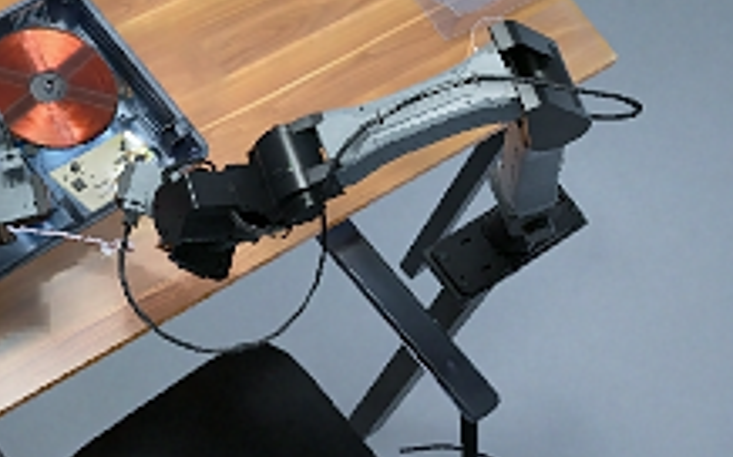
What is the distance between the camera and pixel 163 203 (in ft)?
4.46

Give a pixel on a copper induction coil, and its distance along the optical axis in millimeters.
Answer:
(48, 72), 1645 millimeters

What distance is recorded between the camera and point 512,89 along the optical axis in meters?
1.32

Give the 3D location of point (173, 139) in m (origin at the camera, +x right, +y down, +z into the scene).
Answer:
(-0.218, -0.101, 1.665)

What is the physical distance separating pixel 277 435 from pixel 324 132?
653mm

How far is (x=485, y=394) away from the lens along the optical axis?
5.802ft

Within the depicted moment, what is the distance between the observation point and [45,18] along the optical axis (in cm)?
170.9

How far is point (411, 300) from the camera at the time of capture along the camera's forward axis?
1.80m

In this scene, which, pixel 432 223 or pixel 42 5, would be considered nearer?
pixel 42 5

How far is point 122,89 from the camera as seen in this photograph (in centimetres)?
167.4

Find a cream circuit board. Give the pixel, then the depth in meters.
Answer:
(105, 173), 1.643 meters

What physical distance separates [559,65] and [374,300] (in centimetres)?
49.3

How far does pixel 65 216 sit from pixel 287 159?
387mm

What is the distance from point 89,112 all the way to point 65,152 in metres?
0.05

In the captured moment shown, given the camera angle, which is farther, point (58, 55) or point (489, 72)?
point (58, 55)

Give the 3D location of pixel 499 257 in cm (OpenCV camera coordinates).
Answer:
(15.7, 3.4, 173.4)

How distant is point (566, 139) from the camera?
4.618 feet

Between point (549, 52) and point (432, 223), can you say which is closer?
point (549, 52)

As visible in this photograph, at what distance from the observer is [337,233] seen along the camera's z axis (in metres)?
1.81
